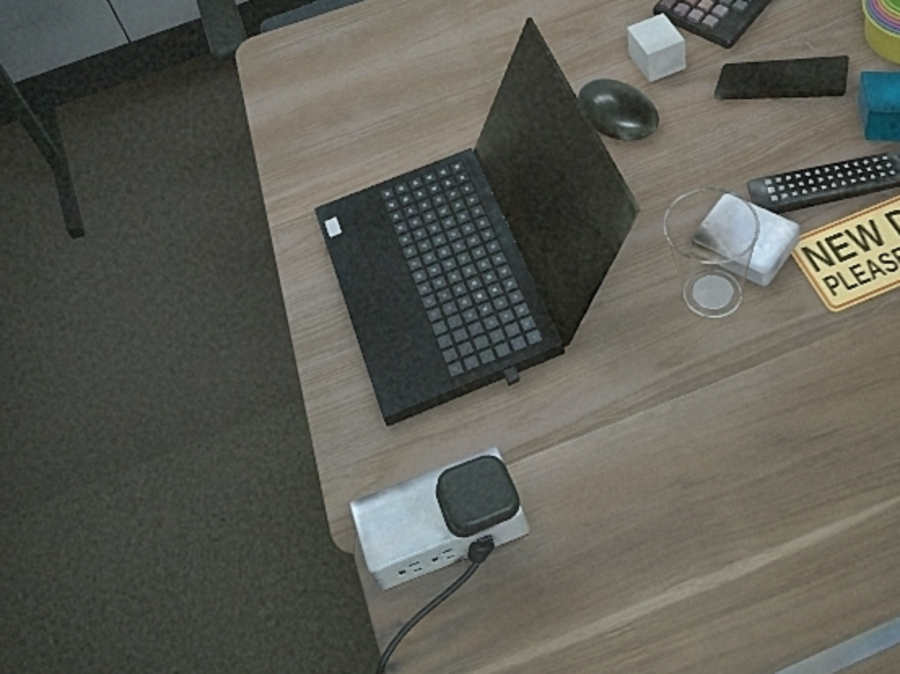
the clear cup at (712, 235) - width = 0.08 m.
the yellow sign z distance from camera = 1.26 m.
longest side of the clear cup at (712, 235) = 0.13 m.
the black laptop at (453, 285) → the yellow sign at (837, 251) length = 0.41 m.
